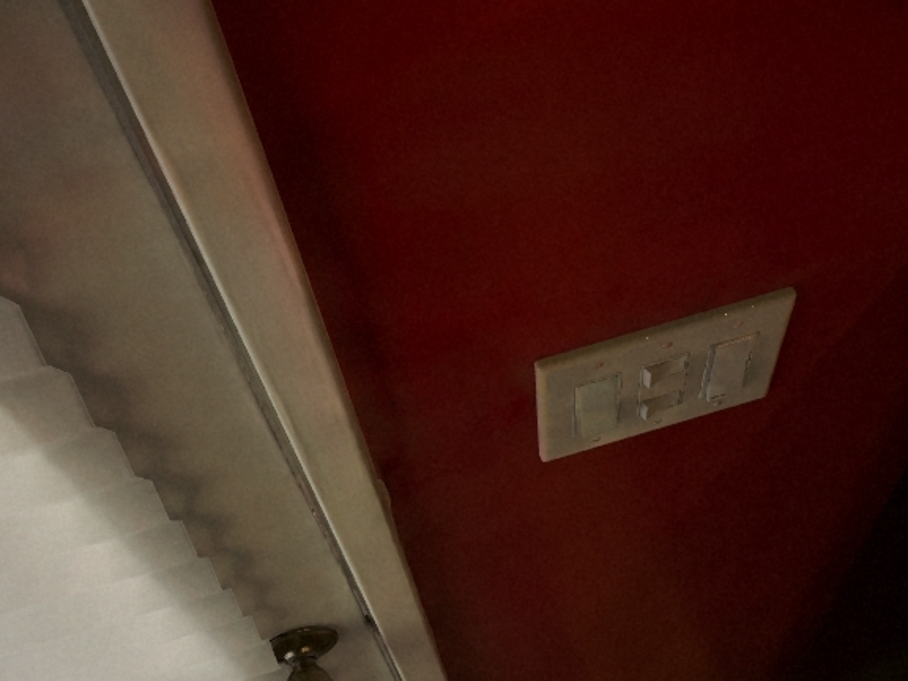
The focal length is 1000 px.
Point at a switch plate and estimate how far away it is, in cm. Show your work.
Pixel: (550, 379)
Opposite edges: (537, 412), (783, 340)
Size in the image = √((783 − 537)² + (412 − 340)²) = 256 px
Real size ≈ 17.0 cm
Distance from the camera = focal length × real size ÷ size in the image = 1000 × 17.0 ÷ 256 = 66.4 cm
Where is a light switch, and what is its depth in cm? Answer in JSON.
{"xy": [735, 357], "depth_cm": 65.9}
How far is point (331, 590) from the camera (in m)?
0.812
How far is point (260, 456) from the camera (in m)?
0.630
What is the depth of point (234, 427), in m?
0.598
